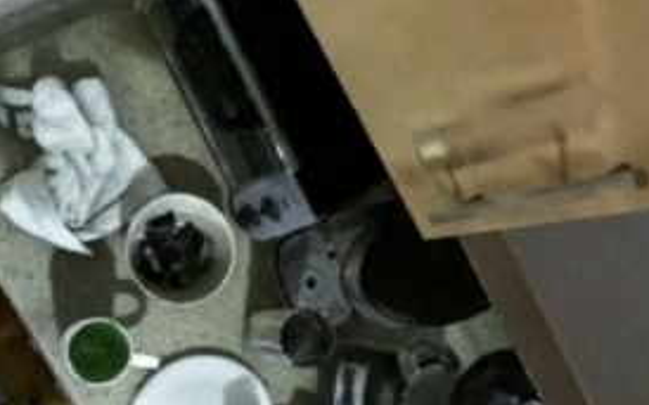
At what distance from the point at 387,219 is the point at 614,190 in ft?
1.916

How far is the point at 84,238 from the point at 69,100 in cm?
18.9

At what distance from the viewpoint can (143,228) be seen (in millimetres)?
1207

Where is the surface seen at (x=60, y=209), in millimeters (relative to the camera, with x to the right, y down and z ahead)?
(-358, 11, 1128)

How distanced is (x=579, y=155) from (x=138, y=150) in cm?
83.0

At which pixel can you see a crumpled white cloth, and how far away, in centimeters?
(84, 152), 116.4 centimeters

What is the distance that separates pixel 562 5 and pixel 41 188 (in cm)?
83.4

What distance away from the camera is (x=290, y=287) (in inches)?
50.46

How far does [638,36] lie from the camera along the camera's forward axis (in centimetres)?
43.9

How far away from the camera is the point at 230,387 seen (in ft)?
4.083

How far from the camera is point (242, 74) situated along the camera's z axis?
1082 mm

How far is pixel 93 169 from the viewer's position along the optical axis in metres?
1.173

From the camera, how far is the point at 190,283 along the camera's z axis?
122.7 cm

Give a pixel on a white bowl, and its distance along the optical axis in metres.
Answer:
[211, 221], 1.216 metres

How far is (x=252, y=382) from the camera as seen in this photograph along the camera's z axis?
1.242 meters

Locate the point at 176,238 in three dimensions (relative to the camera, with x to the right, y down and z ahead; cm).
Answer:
(-21.7, 5.3, 122.2)
